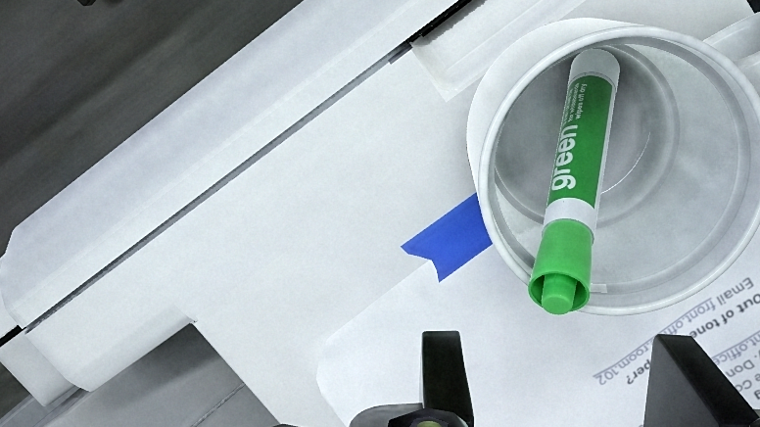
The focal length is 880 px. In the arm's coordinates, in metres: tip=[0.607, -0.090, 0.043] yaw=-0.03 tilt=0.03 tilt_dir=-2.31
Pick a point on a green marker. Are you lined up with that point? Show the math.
Green marker: at (570, 177)
Going straight down, the gripper lands at: (498, 218)
Error right in the image ≈ 0.024 m
Error up in the image ≈ 0.012 m
Image right, in the arm's axes = (cos(yaw), sin(yaw)) = (cos(-0.03), sin(-0.03)) = (1.000, -0.030)
Image up, in the arm's axes = (-sin(yaw), cos(yaw)) = (0.030, 1.000)
Move = error right × image right + error up × image up = 0.024 × (1.000, -0.030) + 0.012 × (0.030, 1.000) = (0.024, 0.011) m
Goal = tip + move = (0.607, -0.090) + (0.024, 0.011) = (0.631, -0.079) m
Distance to move = √(0.024² + 0.011²) = 0.026 m
Lined up (within 0.02 m)? 0.026 ≥ 0.02, so no
